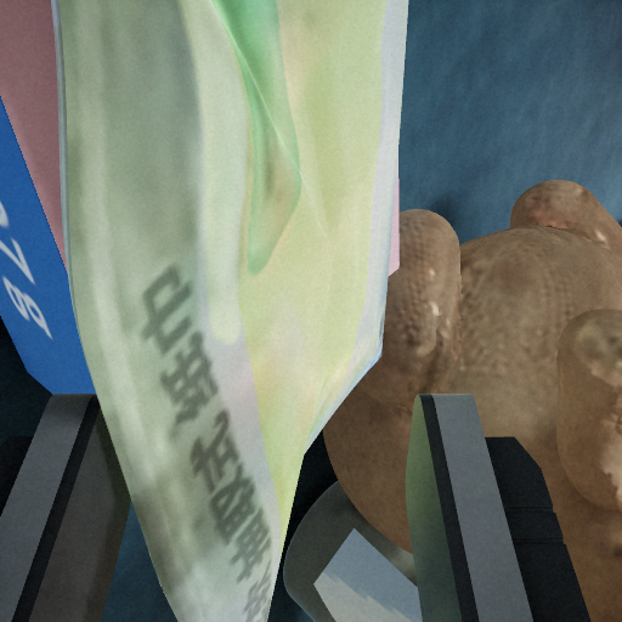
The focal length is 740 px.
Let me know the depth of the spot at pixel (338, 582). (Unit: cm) I'd say 24.6 centimeters.
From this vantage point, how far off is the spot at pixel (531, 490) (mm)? Looks like 86 millimeters.
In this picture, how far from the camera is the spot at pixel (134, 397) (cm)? The spot at pixel (134, 397) sits about 9.0 centimeters away.
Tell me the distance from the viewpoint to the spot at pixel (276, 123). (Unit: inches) Roughly 4.0 inches.
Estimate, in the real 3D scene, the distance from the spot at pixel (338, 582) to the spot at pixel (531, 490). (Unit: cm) That's roughly 17.6 centimeters.
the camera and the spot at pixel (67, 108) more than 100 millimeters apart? no
